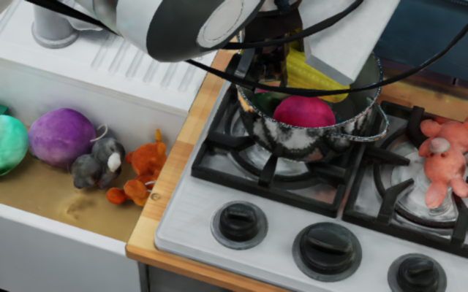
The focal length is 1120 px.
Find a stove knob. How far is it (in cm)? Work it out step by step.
Location: (320, 251)
Endpoints: (299, 248), (356, 248)
Size in the image = 356 - 299 = 57 px
Physical size ~ 4.9 cm
Depth = focal length * physical size / size in the image = 1120 * 4.9 / 57 = 96.3 cm
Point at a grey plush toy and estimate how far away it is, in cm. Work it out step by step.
Location: (105, 149)
Endpoints: (78, 189), (117, 140)
Size in the image = sqrt((117 - 78)**2 + (189 - 140)**2) = 63 px
Physical size ~ 6.3 cm
Depth = focal length * physical size / size in the image = 1120 * 6.3 / 63 = 112.0 cm
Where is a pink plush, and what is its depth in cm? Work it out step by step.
Location: (444, 143)
Endpoints: (423, 166), (465, 166)
Size in the image = 465 - 423 = 42 px
Physical size ~ 3.7 cm
Depth = focal length * physical size / size in the image = 1120 * 3.7 / 42 = 98.7 cm
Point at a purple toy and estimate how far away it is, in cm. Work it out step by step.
Location: (61, 147)
Endpoints: (33, 153), (89, 121)
Size in the image = sqrt((89 - 33)**2 + (153 - 121)**2) = 64 px
Physical size ~ 6.5 cm
Depth = focal length * physical size / size in the image = 1120 * 6.5 / 64 = 113.8 cm
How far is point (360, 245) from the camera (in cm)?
97.1
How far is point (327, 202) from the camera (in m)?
1.00
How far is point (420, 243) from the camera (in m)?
0.97
